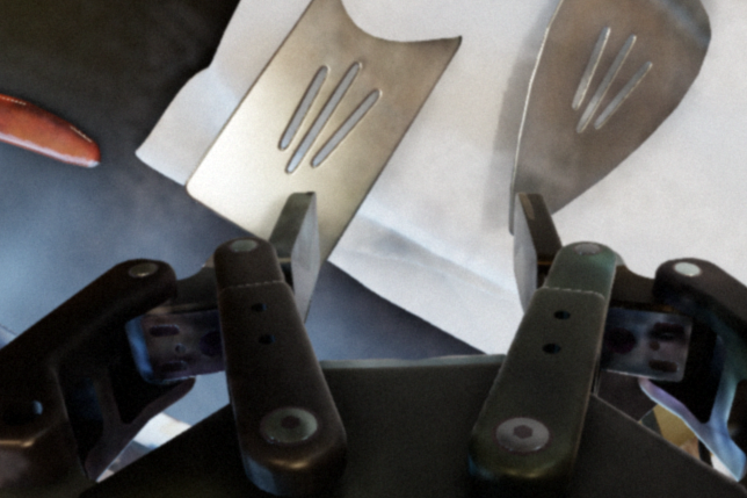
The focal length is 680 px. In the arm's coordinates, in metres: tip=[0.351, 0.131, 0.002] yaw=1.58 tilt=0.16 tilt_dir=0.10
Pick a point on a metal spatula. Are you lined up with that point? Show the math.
Metal spatula: at (258, 124)
Going straight down, the gripper lands at: (416, 115)
Error right in the image ~ -0.052 m
Error up in the image ~ 0.006 m
Image right, in the arm's axes = (cos(yaw), sin(yaw)) = (cos(1.58), sin(1.58)) = (-0.009, 1.000)
Image up, in the arm's axes = (-sin(yaw), cos(yaw)) = (-1.000, -0.009)
Move = error right * image right + error up * image up = -0.052 * (-0.009, 1.000) + 0.006 * (-1.000, -0.009) = (-0.006, -0.052) m
Target = tip + move = (0.351, 0.131) + (-0.006, -0.052) = (0.345, 0.079) m
Distance to move = sqrt((-0.006)**2 + (-0.052)**2) = 0.052 m
Lined up (within 0.02 m)? 0.052 >= 0.02, so no
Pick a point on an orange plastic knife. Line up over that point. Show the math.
Orange plastic knife: at (9, 110)
Going straight down, the gripper lands at: (416, 115)
Error right in the image ~ -0.184 m
Error up in the image ~ -0.005 m
Image right, in the arm's axes = (cos(yaw), sin(yaw)) = (cos(1.58), sin(1.58)) = (-0.009, 1.000)
Image up, in the arm's axes = (-sin(yaw), cos(yaw)) = (-1.000, -0.009)
Move = error right * image right + error up * image up = -0.184 * (-0.009, 1.000) + (-0.005) * (-1.000, -0.009) = (0.007, -0.184) m
Target = tip + move = (0.351, 0.131) + (0.007, -0.184) = (0.358, -0.053) m
Distance to move = sqrt(0.007**2 + (-0.184)**2) = 0.184 m
Lined up before moving (within 0.02 m)? 0.184 >= 0.02, so no
